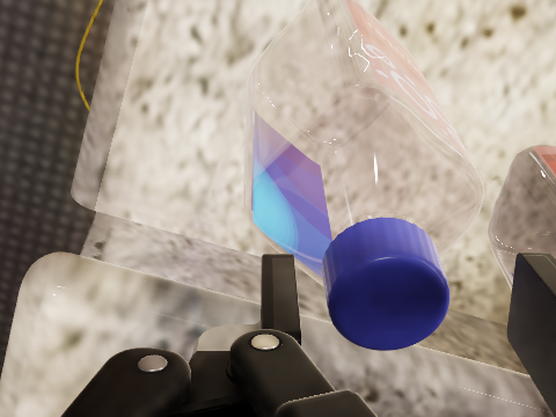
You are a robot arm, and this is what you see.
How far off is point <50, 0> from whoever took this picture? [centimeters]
119.8 centimeters
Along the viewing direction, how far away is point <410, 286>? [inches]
7.0 inches
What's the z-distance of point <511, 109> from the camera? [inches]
13.5 inches
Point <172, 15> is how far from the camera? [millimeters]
318 millimeters
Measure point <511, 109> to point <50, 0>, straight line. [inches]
40.2 inches
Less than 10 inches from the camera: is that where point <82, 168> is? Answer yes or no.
no
